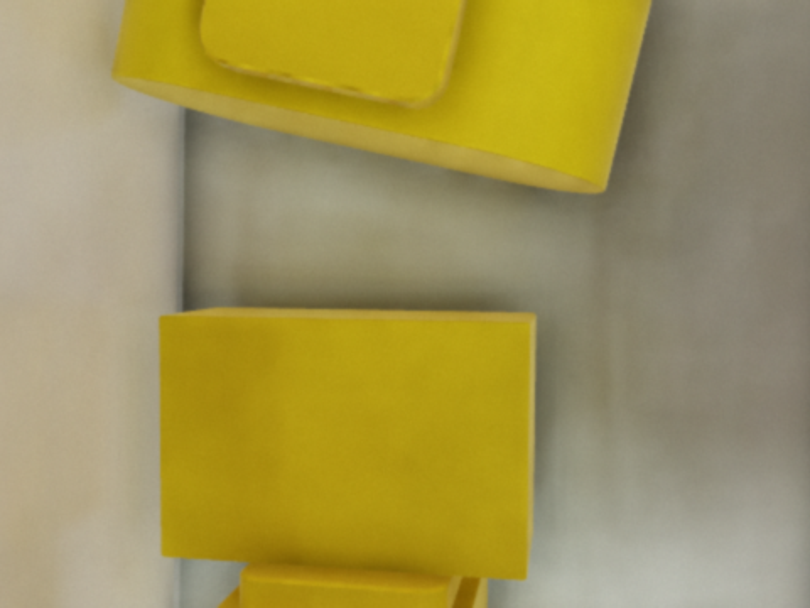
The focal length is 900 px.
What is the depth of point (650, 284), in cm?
13.0
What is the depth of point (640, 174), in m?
0.129
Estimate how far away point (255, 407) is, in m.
0.115
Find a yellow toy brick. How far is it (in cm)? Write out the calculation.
Position in the image: (351, 409)
Edges: (160, 440), (534, 446)
Size in the image = sqrt((534 - 160)^2 + (446 - 440)^2) = 374 px
Physical size: about 4.9 cm
Depth = focal length * physical size / size in the image = 900 * 4.9 / 374 = 11.8 cm
